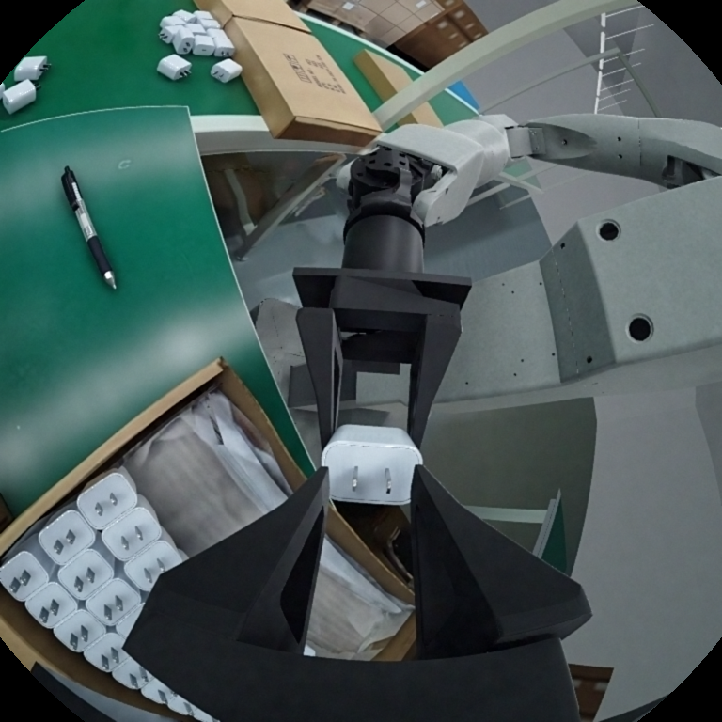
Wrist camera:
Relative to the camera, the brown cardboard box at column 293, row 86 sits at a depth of 390 mm.
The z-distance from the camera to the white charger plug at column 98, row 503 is 132 mm.
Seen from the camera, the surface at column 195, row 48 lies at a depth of 309 mm.
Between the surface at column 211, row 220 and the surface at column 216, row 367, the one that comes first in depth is the surface at column 216, row 367.
